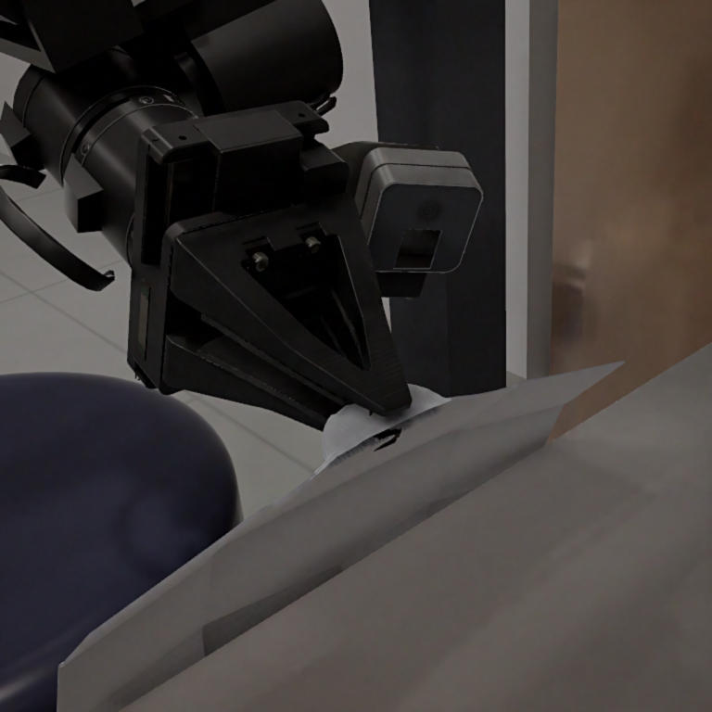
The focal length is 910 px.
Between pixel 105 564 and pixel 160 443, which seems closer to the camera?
pixel 105 564

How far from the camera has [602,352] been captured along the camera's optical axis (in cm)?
101.8

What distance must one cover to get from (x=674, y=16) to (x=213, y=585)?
0.722 metres

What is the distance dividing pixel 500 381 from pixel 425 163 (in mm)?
325

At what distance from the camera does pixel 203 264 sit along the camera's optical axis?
27.3cm

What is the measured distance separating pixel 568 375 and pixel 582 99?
2.219 feet

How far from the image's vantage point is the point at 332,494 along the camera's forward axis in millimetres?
294

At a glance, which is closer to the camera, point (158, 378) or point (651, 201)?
point (158, 378)

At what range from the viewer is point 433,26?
19.75 inches

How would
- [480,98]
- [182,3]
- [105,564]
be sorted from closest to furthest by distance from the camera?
[182,3]
[105,564]
[480,98]

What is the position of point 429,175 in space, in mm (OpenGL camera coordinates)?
(27, 66, -333)

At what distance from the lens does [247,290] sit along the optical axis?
0.276 metres

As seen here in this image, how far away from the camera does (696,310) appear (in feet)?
2.946

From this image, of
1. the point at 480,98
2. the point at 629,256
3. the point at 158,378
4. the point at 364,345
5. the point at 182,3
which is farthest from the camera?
the point at 629,256

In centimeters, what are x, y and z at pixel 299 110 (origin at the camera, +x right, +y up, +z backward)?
(-1.9, 8.1, -30.4)

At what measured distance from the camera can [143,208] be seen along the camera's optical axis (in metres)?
0.289

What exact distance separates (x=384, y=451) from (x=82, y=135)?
16.1 centimetres

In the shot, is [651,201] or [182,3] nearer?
[182,3]

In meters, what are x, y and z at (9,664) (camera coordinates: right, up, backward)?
(-0.139, -0.124, -0.367)

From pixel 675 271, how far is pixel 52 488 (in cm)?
65.2

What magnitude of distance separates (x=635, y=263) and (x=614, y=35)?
0.225m

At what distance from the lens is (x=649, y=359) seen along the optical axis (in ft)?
3.174

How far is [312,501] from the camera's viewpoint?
0.289m
